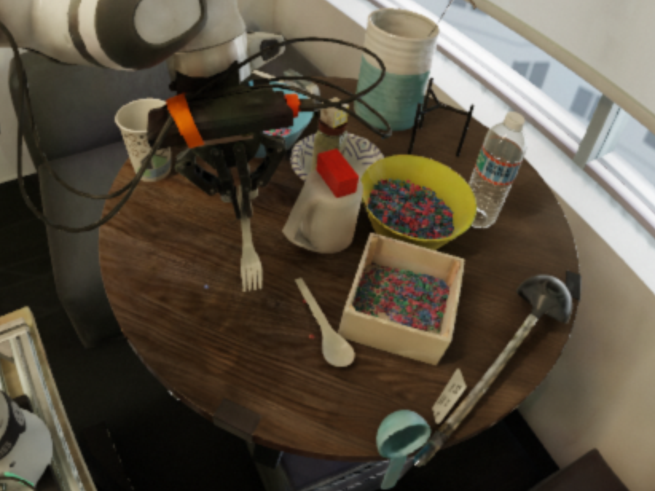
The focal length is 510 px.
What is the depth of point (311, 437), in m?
0.529
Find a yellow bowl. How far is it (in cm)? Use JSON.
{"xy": [466, 201], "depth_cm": 72.8}
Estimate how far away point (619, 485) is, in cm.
98.2
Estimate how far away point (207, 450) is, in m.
1.447
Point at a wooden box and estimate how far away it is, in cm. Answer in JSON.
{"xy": [415, 341], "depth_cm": 57.4}
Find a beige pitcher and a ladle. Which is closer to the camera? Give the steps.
Beige pitcher: pixel (322, 227), depth ≈ 68.6 cm
Ladle: pixel (537, 295), depth ≈ 58.9 cm
Compare the depths: 58.9 < 68.6
Closer to the camera: ladle
